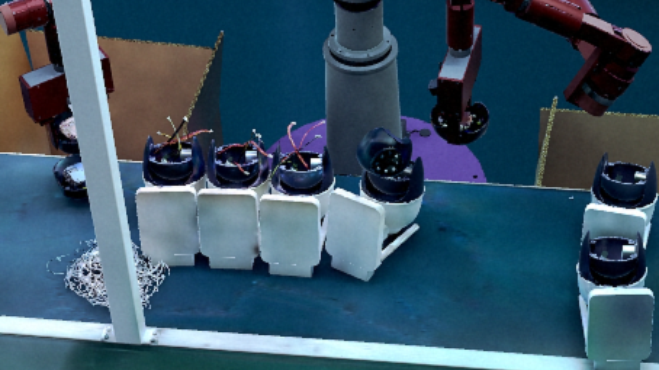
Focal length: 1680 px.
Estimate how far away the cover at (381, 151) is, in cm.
310.6
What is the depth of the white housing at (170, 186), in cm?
312.0
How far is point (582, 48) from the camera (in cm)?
302.2
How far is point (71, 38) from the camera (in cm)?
251.9
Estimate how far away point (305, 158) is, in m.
3.14
